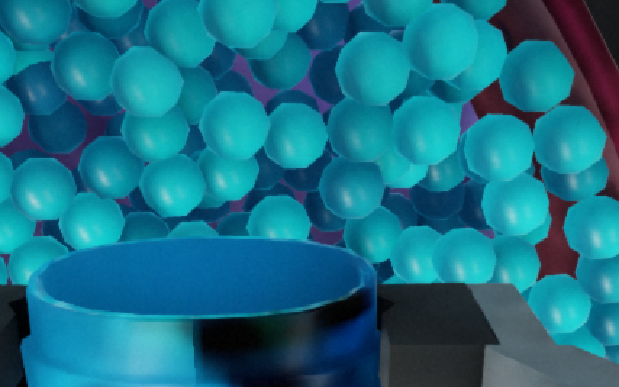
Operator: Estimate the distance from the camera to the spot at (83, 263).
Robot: 0.083 m
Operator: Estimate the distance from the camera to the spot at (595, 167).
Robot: 0.123 m
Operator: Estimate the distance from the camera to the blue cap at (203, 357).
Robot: 0.071 m
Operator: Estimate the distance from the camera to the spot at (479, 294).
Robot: 0.079 m
